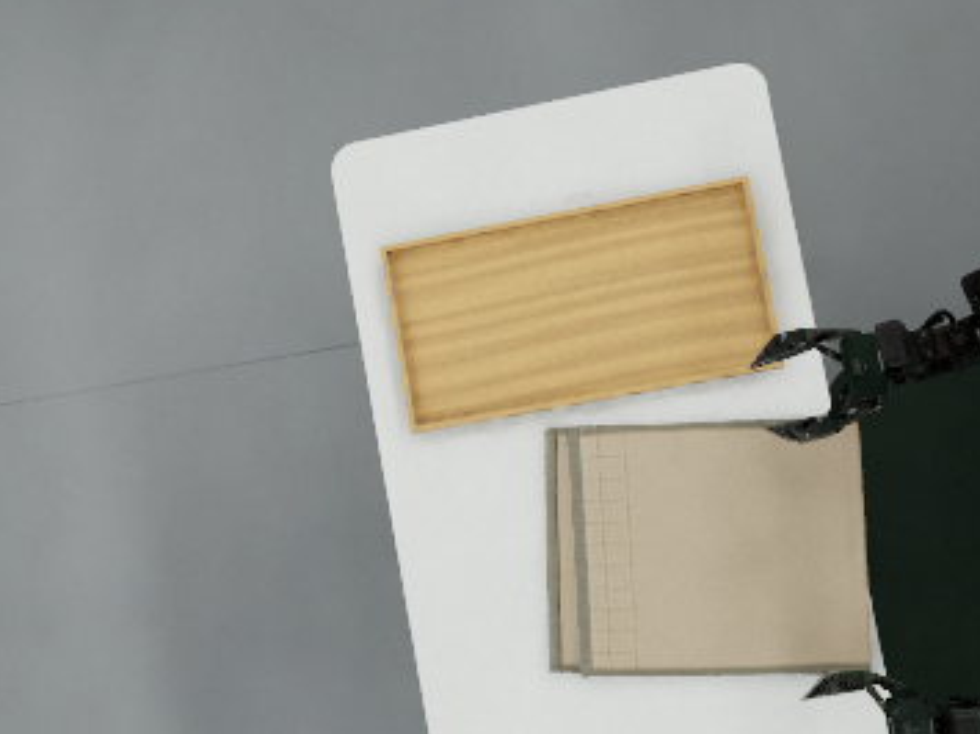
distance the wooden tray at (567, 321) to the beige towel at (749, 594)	0.4 m
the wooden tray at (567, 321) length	0.5 m
